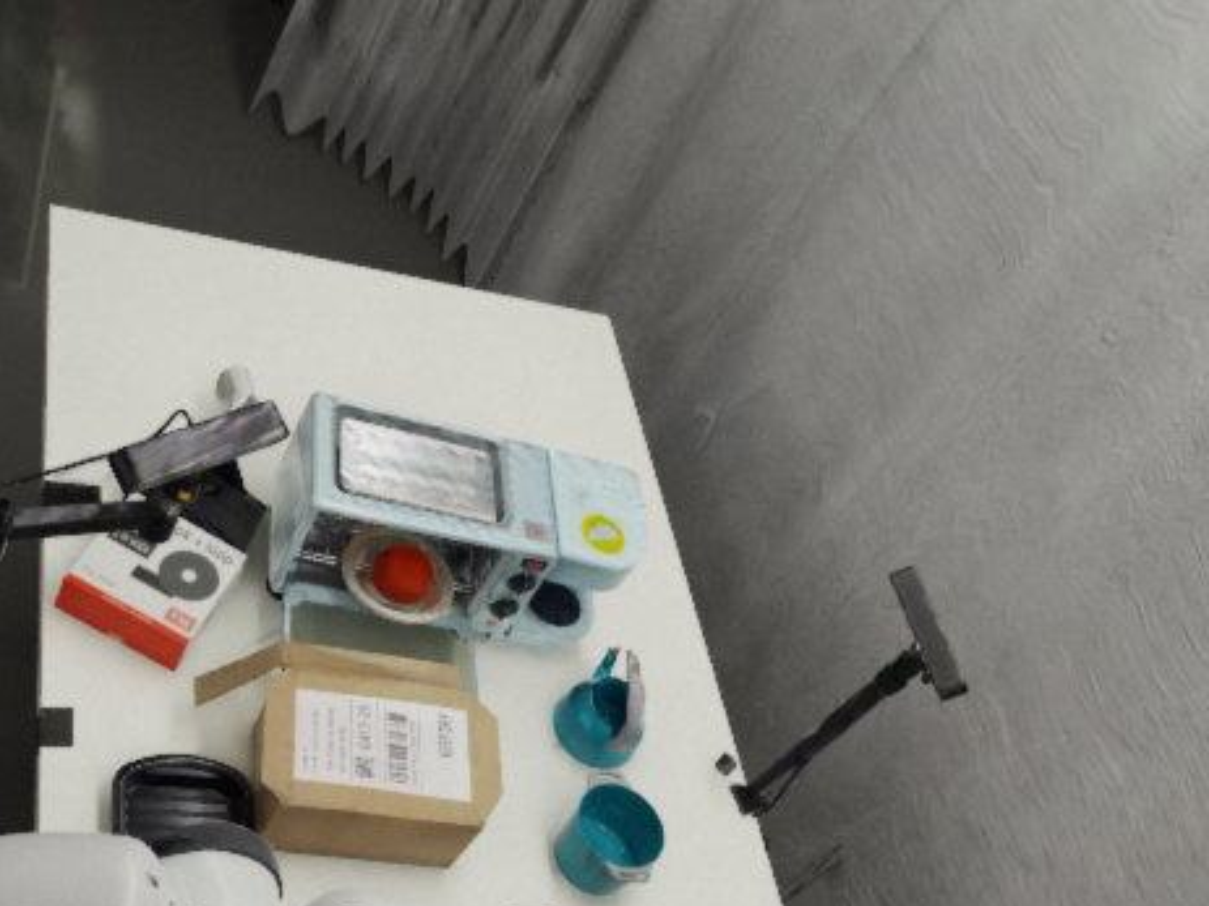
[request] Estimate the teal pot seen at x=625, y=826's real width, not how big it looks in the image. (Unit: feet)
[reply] 0.4
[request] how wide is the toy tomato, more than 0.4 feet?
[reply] no
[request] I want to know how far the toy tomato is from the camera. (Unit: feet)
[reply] 6.1
